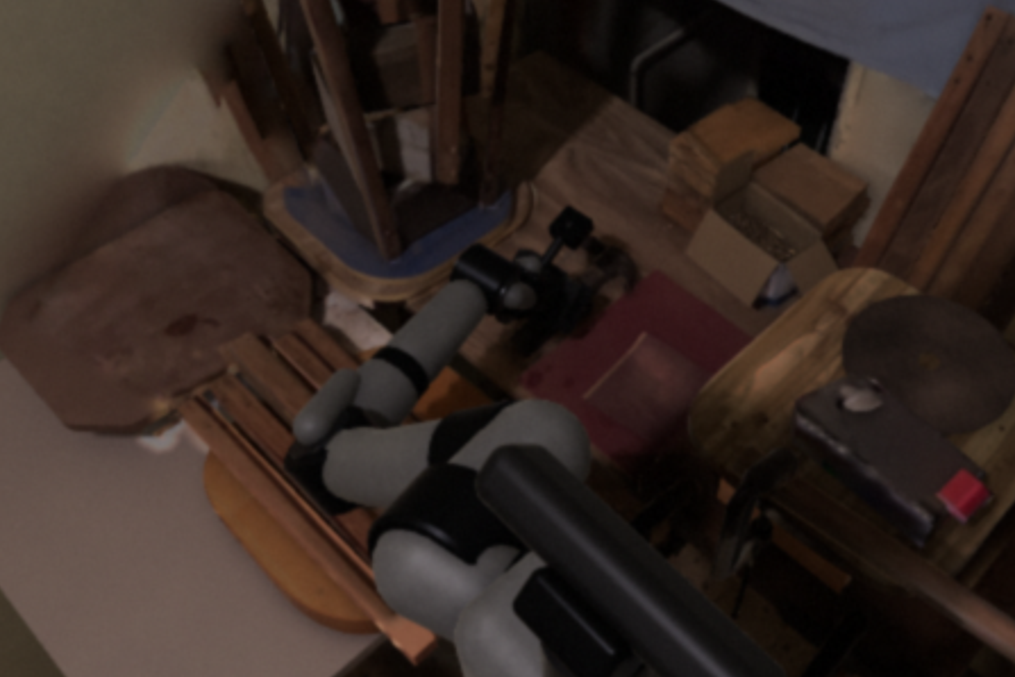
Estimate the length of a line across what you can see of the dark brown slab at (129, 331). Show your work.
True size ≈ 35.2 cm
Edges: (33, 388), (281, 243)
Size in the image = √((281 − 33)² + (388 − 243)²) = 287 px
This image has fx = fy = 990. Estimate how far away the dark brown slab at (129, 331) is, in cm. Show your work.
Depth = focal length × true size / size in the image = 990 × 35.2 / 287 = 121.4 cm
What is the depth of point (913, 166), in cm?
116.1
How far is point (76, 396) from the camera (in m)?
1.190
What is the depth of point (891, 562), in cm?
86.8
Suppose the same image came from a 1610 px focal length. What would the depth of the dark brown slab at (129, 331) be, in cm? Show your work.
Depth = focal length × true size / size in the image = 1610 × 35.2 / 287 = 197.5 cm
